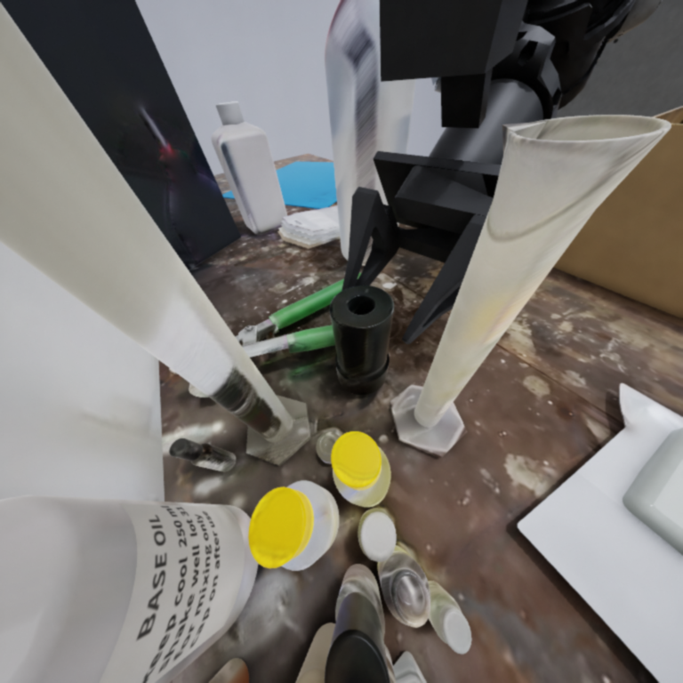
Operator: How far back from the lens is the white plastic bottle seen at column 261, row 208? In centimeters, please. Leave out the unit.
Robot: 35.8
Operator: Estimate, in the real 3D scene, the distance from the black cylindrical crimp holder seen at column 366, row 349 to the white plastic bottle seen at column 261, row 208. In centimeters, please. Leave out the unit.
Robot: 35.8
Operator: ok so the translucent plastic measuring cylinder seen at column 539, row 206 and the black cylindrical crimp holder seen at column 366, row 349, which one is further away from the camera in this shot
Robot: black cylindrical crimp holder
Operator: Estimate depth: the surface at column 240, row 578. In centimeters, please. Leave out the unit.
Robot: 9.8
